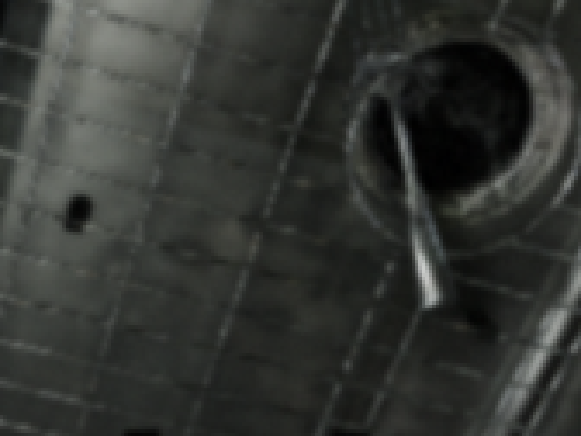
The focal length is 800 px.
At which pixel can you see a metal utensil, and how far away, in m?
(434, 295), 0.438 m

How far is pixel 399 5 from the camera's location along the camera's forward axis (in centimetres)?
41.4

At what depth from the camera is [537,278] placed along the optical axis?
1.574 ft

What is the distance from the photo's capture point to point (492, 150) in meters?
0.47

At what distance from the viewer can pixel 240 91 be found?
420 millimetres

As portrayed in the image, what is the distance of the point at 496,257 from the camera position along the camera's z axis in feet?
1.56

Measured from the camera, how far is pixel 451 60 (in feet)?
1.49

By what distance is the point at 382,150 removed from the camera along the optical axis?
45.6 centimetres
